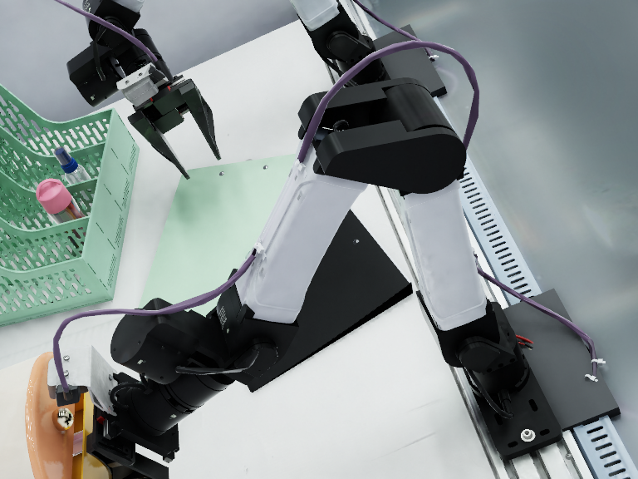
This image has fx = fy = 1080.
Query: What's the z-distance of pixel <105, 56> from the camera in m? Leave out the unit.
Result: 1.48
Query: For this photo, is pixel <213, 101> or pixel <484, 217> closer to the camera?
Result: pixel <484, 217>
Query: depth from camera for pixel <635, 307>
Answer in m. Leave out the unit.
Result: 1.24
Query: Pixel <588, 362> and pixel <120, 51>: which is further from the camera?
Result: pixel <120, 51>
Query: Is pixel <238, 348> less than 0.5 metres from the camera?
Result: No
